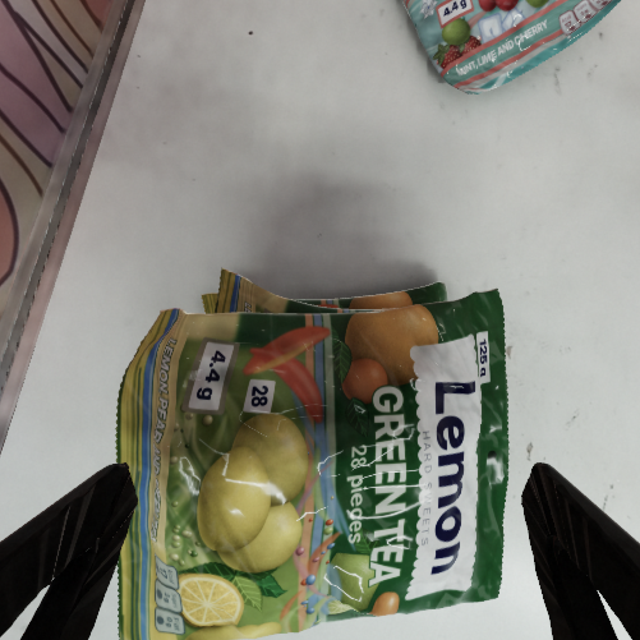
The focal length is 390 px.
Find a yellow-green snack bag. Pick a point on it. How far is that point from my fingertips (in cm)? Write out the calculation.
Where the fingertips would meet: at (327, 486), depth ≈ 9.3 cm
Yellow-green snack bag: at (369, 422), depth ≈ 13.7 cm
Ahead = object depth − fingertip depth = 13.7 − 9.3 = 4.4 cm
Right of the fingertips ≈ 1.1 cm
Down from the fingertips ≈ 0.1 cm
Straight-line distance = √(ahead² + right² + down²) = √(4.4² + 1.1² + 0.1²) = 4.5 cm
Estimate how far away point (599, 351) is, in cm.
25.7
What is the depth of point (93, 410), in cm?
24.5
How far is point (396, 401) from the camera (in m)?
0.137
